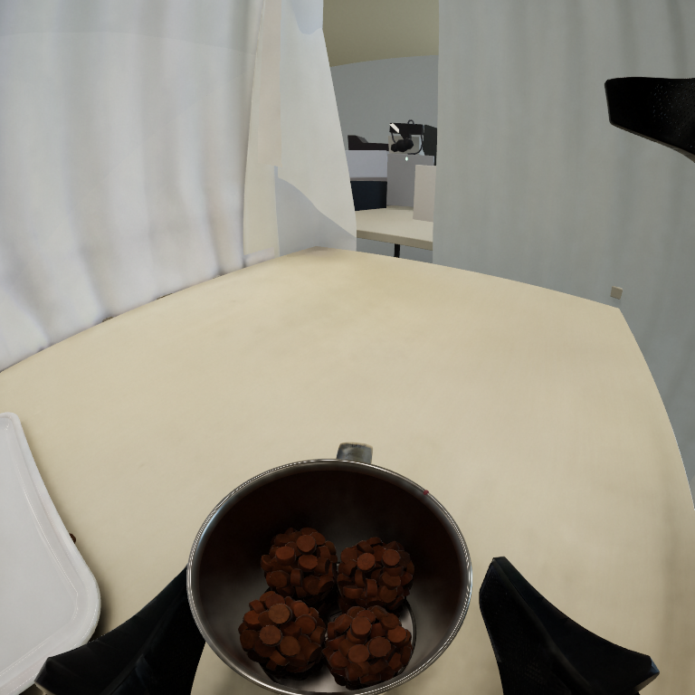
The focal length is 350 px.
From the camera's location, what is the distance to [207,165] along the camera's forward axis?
52.4 centimetres

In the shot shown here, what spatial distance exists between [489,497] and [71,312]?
532mm

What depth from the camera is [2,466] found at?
170 millimetres

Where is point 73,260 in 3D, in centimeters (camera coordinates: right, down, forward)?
(-38.0, -12.1, 36.9)

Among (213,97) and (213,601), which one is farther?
(213,97)

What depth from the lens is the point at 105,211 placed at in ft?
1.278

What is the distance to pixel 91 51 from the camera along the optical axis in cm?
26.1

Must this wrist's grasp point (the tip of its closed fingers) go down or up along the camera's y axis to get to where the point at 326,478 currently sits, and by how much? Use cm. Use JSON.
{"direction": "up", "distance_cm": 3.4}

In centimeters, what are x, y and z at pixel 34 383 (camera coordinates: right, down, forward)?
(-35.3, 4.0, 28.1)

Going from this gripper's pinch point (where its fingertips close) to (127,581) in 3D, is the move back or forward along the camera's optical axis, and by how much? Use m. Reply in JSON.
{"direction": "forward", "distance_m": 0.028}

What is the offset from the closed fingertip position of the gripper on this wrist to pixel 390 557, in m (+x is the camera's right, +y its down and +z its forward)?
(0.015, -0.007, 0.008)

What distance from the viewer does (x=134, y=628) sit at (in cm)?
6.0

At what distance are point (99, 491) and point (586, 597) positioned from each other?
11.91 inches

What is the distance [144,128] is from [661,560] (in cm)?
73.7

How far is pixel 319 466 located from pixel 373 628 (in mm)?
62

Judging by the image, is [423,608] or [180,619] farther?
[423,608]

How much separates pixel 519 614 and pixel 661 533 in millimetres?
178

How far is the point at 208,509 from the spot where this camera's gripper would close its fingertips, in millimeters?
117

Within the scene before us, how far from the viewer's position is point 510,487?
7.81 inches

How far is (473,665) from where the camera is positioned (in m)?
0.102

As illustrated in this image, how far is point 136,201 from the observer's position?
429 millimetres

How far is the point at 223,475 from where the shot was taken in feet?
0.681

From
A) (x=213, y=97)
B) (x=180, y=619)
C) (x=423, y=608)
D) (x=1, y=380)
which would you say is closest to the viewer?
(x=180, y=619)

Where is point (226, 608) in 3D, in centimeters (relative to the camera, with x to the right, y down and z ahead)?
(-4.3, 9.4, 9.6)

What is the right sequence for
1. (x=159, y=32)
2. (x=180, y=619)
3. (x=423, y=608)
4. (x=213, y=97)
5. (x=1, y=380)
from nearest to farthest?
(x=180, y=619) → (x=423, y=608) → (x=1, y=380) → (x=159, y=32) → (x=213, y=97)

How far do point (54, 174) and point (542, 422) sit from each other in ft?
2.041

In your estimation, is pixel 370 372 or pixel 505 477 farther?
pixel 370 372
